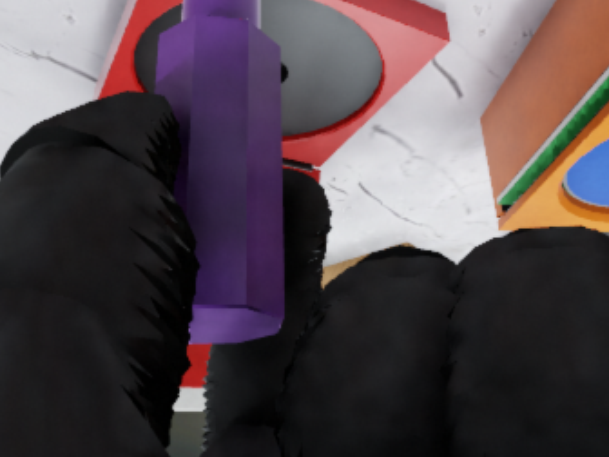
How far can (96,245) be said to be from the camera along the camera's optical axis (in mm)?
64

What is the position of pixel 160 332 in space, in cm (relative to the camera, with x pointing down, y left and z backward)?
(1.0, 1.3, -6.3)

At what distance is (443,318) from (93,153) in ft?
0.151

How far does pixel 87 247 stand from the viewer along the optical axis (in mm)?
63

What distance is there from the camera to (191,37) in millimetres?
116

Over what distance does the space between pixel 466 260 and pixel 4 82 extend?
35.4 centimetres

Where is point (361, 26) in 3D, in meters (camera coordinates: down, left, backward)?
(-0.093, -0.027, -0.296)

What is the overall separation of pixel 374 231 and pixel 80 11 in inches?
12.30

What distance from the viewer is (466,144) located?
429 mm

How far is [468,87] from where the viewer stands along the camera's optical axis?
0.371 m

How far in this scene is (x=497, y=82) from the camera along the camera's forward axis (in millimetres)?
366

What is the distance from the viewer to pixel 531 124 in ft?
1.071

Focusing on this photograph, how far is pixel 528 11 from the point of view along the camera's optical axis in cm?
31.3

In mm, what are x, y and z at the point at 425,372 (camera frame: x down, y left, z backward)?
(11, -9, -49)

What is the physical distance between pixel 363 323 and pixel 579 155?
26.7 centimetres

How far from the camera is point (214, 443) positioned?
11.9cm

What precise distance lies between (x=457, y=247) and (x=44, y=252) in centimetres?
56.7

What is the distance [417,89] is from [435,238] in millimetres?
233
